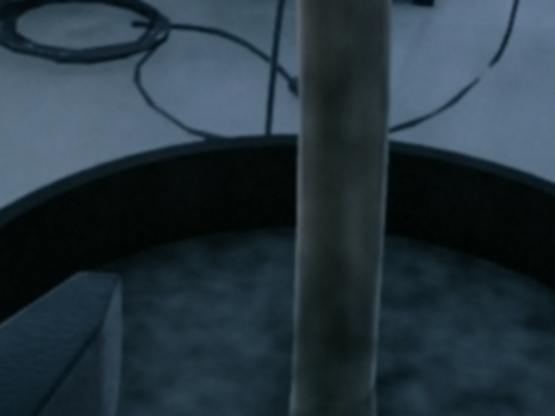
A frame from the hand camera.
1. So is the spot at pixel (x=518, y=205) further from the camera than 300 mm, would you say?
no
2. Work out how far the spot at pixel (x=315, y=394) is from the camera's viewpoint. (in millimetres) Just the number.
136
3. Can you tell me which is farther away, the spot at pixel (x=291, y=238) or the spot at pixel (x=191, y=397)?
spot at pixel (x=291, y=238)
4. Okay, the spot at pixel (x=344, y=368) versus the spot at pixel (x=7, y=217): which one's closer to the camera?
spot at pixel (x=344, y=368)
